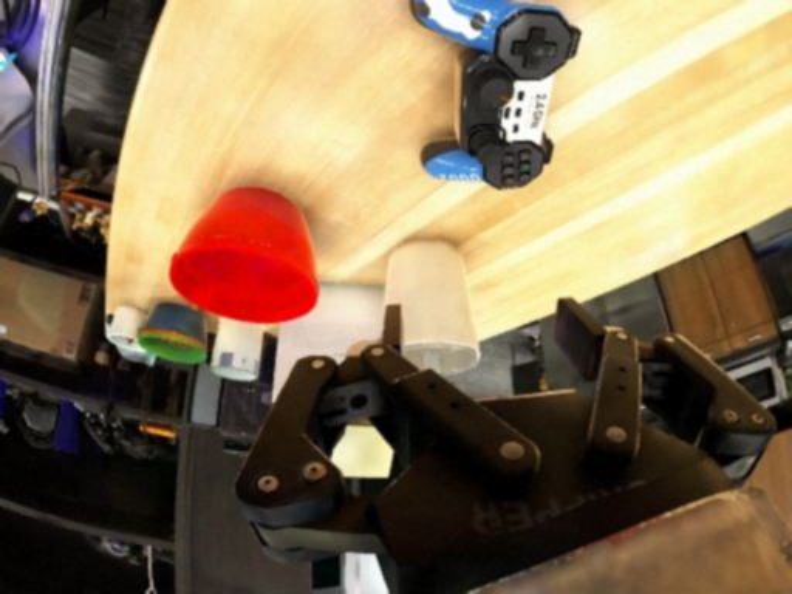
**Is the gripper's aim off the game controller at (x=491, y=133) by no more than 0.04 m? Reply YES or NO.**
NO

**Is the gripper's aim off the white cup at (x=429, y=319) by no more than 0.04 m? Reply YES or NO.**
NO

**Is the gripper's aim off the spot at (x=435, y=277) by no more than 0.029 m? Reply YES or NO.**
NO

**Am I, at my fingertips, closer than 0.2 m to the red measuring bowl at (x=223, y=269)? Reply YES or NO.**
NO

